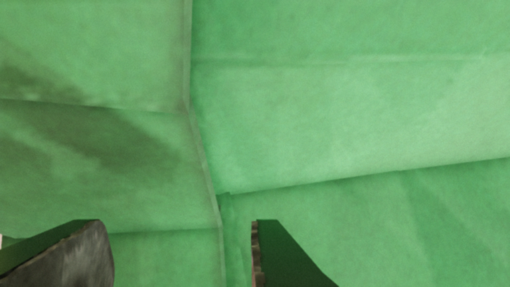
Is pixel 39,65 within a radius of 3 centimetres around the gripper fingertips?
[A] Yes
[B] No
B
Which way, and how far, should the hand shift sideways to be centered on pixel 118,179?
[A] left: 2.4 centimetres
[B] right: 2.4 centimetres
A
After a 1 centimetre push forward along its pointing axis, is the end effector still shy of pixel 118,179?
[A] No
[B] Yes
B
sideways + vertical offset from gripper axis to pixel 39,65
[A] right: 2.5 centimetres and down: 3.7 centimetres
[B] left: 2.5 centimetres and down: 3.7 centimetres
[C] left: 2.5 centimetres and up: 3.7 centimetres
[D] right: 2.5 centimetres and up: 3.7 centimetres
C
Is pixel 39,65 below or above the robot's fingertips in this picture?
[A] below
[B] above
B
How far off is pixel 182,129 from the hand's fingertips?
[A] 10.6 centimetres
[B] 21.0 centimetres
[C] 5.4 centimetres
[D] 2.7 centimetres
D
